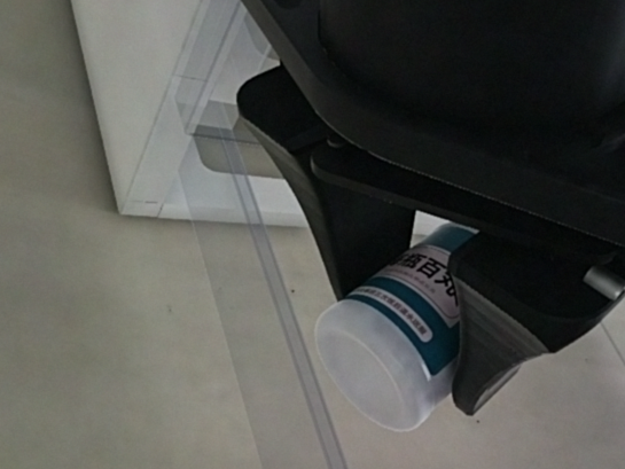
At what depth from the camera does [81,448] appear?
0.244 m

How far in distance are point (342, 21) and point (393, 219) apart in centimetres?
8.0

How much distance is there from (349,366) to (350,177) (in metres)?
0.072

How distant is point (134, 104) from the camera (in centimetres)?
30.5

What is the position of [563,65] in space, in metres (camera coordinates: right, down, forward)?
(0.035, -0.024, 0.094)

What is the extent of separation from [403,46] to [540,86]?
0.067 feet

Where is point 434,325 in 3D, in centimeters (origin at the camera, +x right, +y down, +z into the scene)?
(2.9, 2.2, 15.8)

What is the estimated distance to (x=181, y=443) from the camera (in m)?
0.261

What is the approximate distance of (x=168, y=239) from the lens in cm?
32.5

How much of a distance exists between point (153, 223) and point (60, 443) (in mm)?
117

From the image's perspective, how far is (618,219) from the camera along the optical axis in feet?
0.299

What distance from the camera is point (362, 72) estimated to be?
0.107 metres

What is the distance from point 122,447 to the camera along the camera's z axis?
0.251 metres

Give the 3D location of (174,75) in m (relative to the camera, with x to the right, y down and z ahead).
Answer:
(-0.051, -0.059, 0.268)

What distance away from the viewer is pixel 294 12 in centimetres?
12.5

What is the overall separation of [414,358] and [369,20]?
0.081 m

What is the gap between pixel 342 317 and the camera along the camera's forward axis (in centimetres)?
16.0

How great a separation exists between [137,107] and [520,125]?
231 millimetres
